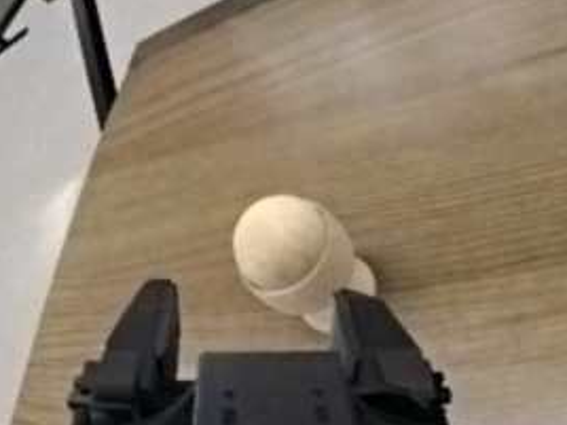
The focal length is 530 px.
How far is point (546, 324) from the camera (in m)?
0.19
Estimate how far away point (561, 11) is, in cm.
26.6
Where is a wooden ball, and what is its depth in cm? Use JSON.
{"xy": [293, 244], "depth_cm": 20.5}
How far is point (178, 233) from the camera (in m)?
0.36
